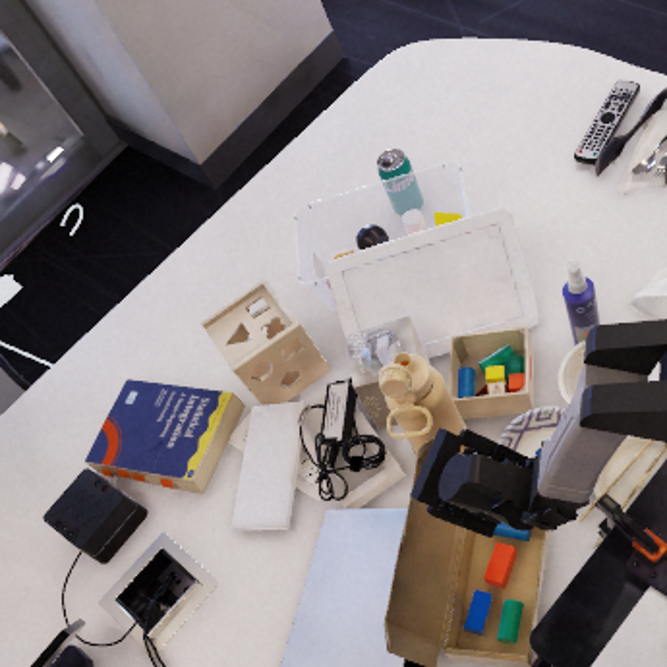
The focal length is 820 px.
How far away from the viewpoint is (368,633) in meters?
1.125

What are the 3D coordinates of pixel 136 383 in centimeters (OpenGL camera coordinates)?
(-36.1, -10.4, -161.1)

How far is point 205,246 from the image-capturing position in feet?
6.007

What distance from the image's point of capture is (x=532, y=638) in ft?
3.122

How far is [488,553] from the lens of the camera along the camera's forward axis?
3.908 ft

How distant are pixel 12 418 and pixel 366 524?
2.770 ft

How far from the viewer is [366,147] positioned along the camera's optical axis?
1833 millimetres

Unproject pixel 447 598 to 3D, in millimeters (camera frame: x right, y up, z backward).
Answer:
(163, -379, -1120)

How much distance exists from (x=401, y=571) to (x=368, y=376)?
34.5 cm

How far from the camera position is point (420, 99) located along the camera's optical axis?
6.107 feet

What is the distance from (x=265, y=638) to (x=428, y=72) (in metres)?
1.266

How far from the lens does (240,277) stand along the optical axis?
5.710 ft

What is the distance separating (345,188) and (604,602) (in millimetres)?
1085

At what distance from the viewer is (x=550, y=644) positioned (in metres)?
0.939
